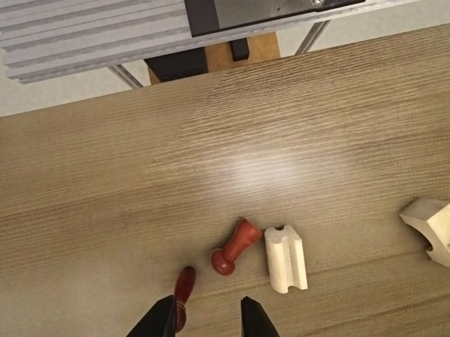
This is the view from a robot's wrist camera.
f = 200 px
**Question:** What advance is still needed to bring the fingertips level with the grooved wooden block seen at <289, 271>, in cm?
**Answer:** 6 cm.

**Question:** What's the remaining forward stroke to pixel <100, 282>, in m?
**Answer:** 0.09 m.

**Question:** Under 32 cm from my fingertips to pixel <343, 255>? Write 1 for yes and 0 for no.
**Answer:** 1

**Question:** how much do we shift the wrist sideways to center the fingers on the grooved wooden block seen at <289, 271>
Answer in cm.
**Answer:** Right: 7 cm.

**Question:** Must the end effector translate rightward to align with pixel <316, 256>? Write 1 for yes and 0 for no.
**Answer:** 1

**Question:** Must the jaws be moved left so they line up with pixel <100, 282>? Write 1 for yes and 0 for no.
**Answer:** 1

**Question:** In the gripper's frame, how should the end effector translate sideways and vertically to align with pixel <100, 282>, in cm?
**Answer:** Left: 12 cm; down: 3 cm.

